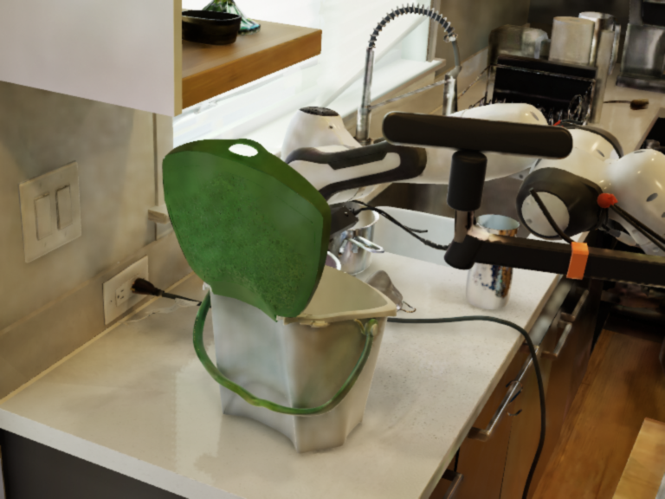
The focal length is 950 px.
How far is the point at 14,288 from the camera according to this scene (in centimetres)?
139.8

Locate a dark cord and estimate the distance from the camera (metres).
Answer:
(542, 437), 1.731 metres

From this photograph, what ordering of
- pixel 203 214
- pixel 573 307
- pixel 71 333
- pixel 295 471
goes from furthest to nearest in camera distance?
pixel 573 307, pixel 71 333, pixel 295 471, pixel 203 214

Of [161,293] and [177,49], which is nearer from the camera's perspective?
[177,49]

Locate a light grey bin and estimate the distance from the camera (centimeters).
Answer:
(314, 311), 144.3 centimeters

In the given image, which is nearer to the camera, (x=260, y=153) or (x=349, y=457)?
(x=260, y=153)

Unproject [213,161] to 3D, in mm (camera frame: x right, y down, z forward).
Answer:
(-146, -108, 1164)

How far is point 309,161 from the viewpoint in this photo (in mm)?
1472

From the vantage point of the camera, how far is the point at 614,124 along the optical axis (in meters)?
2.976

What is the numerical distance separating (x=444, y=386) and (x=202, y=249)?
19.55 inches

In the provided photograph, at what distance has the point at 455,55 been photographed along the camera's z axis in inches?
82.78

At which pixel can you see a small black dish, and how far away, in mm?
(222, 27), 1263 mm

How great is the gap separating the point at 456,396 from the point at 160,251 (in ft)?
1.968

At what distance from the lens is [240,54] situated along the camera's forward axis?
1.247 m

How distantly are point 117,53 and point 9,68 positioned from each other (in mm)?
167

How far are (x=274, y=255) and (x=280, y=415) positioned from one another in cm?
31.3

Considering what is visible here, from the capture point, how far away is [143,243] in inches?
66.23

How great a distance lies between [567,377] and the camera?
8.764 feet

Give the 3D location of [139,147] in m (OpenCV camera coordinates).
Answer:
(-0.327, -0.173, 1.612)

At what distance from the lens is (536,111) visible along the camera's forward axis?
1.346 meters
